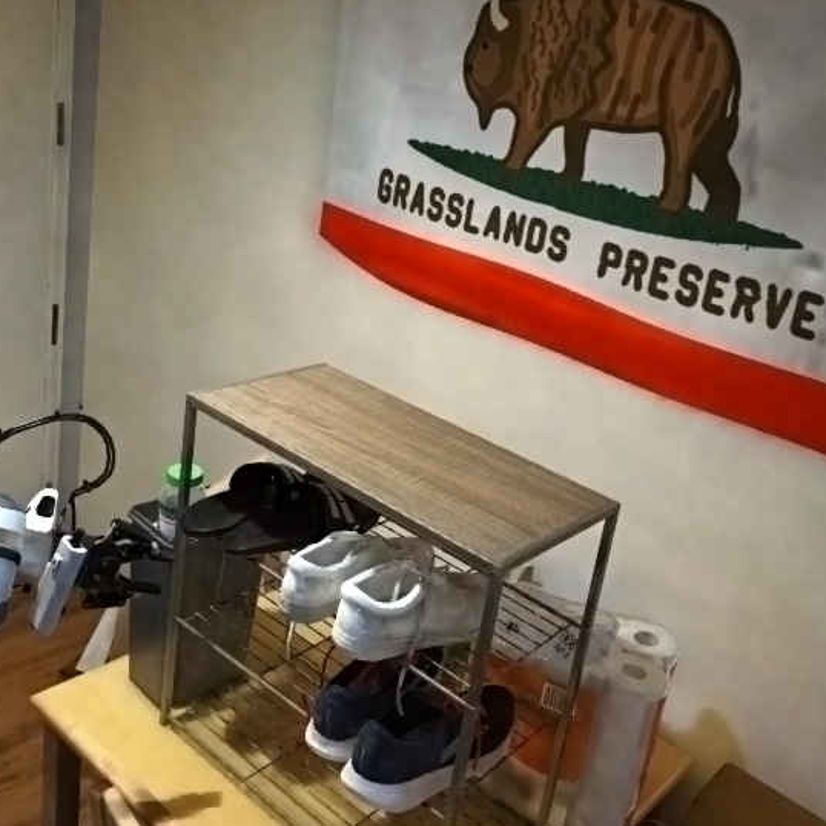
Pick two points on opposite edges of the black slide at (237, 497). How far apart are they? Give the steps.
Physical size: about 21.9 cm
Edge pixels: (179, 521), (300, 473)
Size in pixels = sqrt((300 - 179)^2 + (521 - 473)^2) = 130 px
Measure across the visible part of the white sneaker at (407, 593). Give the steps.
Physical size: about 12.6 cm
Edge pixels: (400, 558), (419, 649)
Size in pixels = sqrt((419 - 400)^2 + (649 - 558)^2) = 93 px
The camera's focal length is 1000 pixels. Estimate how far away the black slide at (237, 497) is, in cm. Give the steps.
Distance from the camera = focal length * physical size / size in pixels = 1000 * 21.9 / 130 = 168.5 cm
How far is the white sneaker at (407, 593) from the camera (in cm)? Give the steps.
Distance from the camera = focal length * physical size / size in pixels = 1000 * 12.6 / 93 = 135.5 cm
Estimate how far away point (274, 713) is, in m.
1.834
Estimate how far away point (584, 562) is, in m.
2.017
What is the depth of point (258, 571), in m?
1.844
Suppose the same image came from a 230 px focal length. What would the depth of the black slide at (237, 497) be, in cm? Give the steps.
Distance from the camera = focal length * physical size / size in pixels = 230 * 21.9 / 130 = 38.7 cm
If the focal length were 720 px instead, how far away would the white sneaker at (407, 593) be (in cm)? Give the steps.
Distance from the camera = focal length * physical size / size in pixels = 720 * 12.6 / 93 = 97.5 cm
